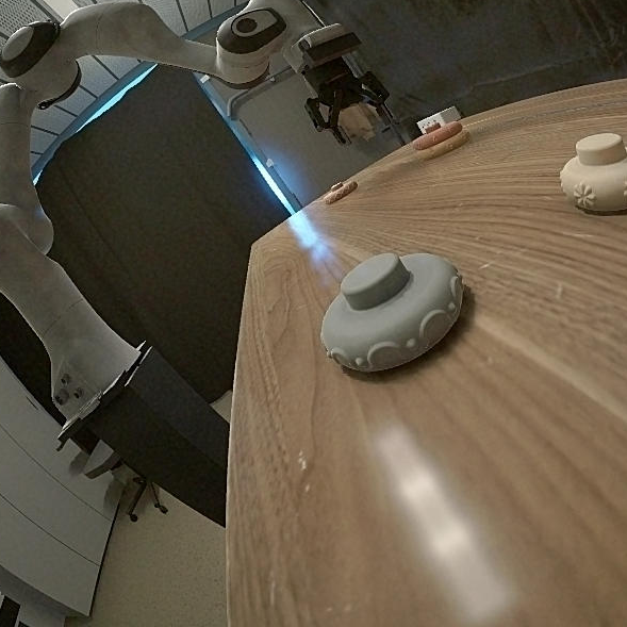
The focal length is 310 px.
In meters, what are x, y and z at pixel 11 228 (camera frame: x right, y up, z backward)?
(-0.459, 0.128, -0.293)

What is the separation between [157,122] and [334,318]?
7.172ft

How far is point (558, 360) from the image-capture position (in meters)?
0.06

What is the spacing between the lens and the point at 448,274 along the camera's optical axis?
0.10 meters

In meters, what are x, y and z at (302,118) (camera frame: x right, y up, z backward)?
(-0.075, 1.329, -1.811)

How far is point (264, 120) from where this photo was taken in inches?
69.72

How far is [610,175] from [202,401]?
0.64m

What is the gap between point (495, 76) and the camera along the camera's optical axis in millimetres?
490

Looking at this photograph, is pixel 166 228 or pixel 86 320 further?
pixel 166 228

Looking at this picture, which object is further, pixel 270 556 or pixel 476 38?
pixel 476 38

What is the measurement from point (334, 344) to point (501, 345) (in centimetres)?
5.7

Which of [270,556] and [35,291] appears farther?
[35,291]

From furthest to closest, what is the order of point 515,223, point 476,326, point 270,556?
point 515,223 > point 476,326 > point 270,556

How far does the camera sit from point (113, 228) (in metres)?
1.74

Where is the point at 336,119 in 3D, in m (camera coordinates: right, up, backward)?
(0.038, 0.316, -0.433)

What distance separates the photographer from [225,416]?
2016mm

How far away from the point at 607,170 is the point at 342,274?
17.3 centimetres

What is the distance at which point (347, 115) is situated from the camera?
1.68m

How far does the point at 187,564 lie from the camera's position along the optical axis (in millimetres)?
1025

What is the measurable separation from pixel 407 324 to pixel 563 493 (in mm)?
66

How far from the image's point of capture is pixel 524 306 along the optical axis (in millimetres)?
85

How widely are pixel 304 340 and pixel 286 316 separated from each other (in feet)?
0.16

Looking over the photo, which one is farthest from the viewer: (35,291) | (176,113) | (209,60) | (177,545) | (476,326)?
(176,113)
